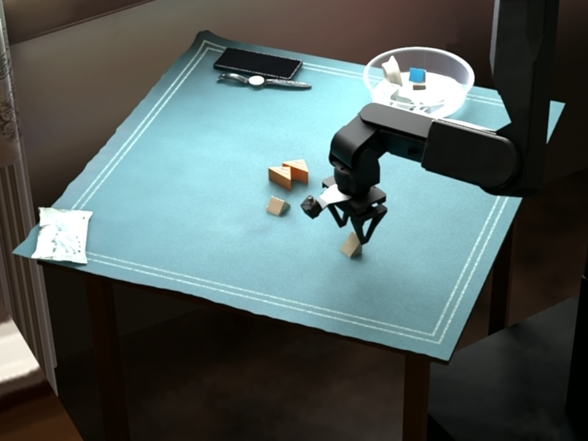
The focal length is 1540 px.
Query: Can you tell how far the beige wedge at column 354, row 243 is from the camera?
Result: 8.8 feet
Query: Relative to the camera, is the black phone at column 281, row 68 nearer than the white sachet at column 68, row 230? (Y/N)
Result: N
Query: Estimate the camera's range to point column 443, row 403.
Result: 10.1 feet
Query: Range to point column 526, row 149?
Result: 7.8 feet
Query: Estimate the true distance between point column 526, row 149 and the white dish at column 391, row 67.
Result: 2.5 feet
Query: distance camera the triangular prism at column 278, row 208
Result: 9.1 feet
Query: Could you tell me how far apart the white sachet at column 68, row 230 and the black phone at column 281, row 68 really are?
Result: 2.2 feet
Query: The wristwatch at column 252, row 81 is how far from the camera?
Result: 10.3 feet
